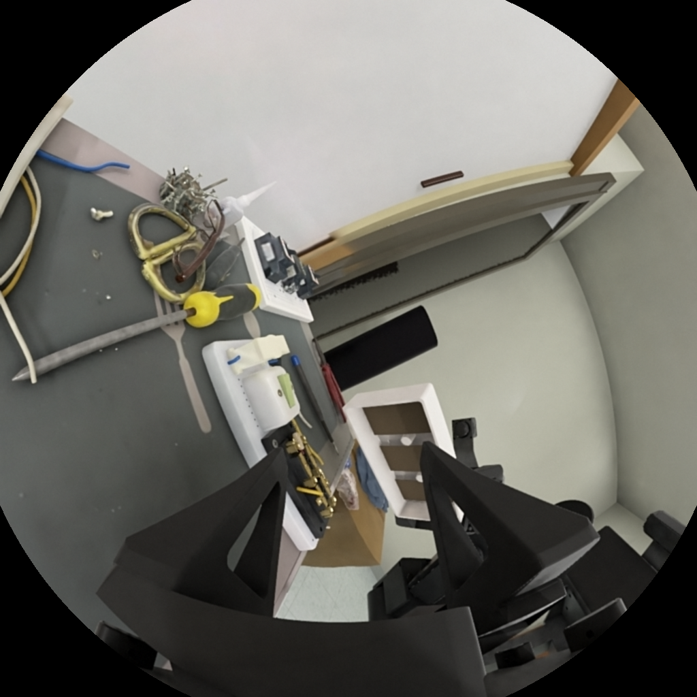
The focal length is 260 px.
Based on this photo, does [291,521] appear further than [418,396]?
Yes

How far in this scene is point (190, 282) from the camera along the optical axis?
0.23m

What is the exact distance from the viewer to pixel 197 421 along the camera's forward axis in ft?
0.58

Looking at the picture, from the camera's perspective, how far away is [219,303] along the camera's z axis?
0.714 feet

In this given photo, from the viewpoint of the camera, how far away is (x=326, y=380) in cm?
54.8

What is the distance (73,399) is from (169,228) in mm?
202

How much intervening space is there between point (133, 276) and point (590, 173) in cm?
148.7

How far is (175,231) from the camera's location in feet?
0.72

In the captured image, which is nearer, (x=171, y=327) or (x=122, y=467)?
(x=122, y=467)

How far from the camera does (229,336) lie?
26.9 cm

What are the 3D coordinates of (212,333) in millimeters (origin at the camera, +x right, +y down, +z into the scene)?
(-137, -15, 241)

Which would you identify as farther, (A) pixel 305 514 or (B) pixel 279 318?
(B) pixel 279 318

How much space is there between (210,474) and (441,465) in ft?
0.56

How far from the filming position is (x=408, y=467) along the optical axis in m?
0.18

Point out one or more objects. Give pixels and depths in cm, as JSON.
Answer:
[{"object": "brown framed eyeglasses", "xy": [198, 252], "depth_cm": 21.2}, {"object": "yellow scissors", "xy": [156, 281], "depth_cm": 16.9}, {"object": "pale plastic bag", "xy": [346, 493], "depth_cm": 79.9}, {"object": "black cylinder", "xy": [379, 345], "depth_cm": 109.4}, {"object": "white power strip", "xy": [269, 404], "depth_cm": 23.2}]

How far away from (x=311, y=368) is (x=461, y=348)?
5.198 feet

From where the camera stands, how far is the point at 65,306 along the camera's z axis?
89mm

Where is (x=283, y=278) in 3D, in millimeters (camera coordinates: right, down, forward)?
(-111, -120, 429)
